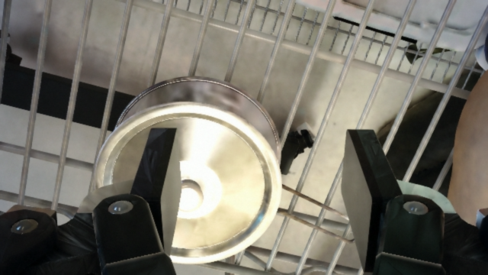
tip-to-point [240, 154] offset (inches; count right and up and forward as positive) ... 0, -2, 4
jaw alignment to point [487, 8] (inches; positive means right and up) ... 5, 0
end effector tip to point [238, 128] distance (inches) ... 4
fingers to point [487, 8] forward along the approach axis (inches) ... 6
